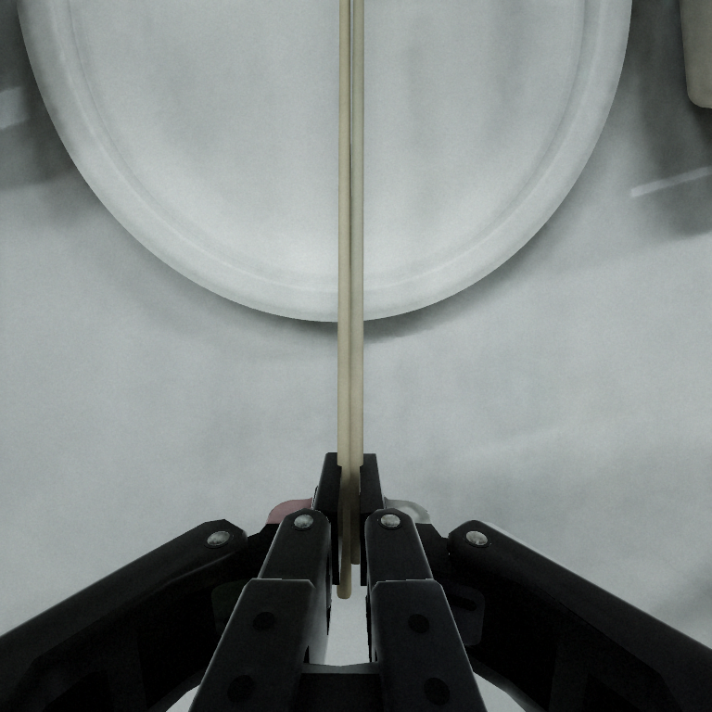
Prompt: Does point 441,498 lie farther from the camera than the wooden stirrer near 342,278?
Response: yep

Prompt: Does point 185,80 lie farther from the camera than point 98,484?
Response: nope

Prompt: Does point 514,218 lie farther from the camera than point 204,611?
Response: yep

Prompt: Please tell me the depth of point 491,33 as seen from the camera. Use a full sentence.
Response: The camera sees point 491,33 at a depth of 14.9 cm.

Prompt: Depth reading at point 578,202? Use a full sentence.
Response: The camera sees point 578,202 at a depth of 16.6 cm.

